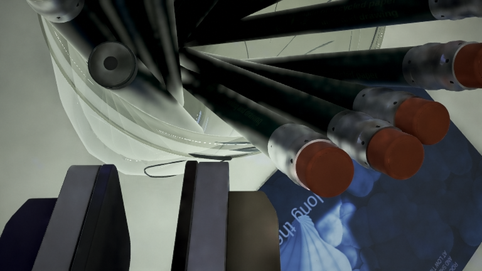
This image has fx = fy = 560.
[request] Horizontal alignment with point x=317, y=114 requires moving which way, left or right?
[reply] Right, I think.
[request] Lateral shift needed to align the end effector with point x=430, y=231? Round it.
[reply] Looks like 0.11 metres right.
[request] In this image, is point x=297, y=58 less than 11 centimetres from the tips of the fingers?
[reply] yep
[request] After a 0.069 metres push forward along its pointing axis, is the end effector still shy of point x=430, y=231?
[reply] yep
